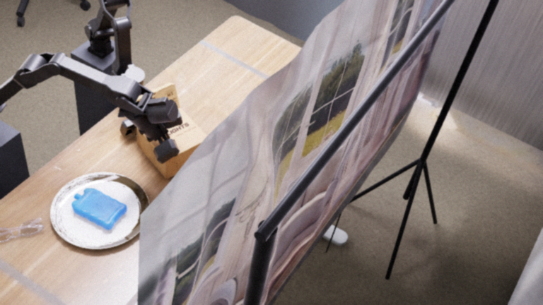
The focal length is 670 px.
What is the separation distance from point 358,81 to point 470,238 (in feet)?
5.986

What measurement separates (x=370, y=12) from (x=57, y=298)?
1.009 m

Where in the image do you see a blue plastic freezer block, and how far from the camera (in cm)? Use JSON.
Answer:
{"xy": [85, 207], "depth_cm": 178.7}

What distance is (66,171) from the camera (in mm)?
1897

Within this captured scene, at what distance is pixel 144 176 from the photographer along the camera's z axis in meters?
1.922

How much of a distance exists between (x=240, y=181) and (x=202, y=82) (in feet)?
4.200

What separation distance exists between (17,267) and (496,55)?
252.3 centimetres

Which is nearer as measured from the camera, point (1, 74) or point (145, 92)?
point (145, 92)

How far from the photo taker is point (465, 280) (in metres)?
2.878

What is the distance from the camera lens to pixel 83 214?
1777 mm

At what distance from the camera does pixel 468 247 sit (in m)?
3.001

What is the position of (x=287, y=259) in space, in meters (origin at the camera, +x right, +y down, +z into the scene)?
(0.042, 0.281, 1.749)

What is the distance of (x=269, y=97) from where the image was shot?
39.80 inches

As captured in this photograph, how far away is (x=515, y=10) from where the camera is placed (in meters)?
3.131

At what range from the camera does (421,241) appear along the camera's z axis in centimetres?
299.0

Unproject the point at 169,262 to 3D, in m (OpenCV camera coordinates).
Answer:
(-0.134, 0.144, 0.873)

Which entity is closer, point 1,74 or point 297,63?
point 297,63

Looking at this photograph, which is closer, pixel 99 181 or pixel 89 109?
pixel 99 181
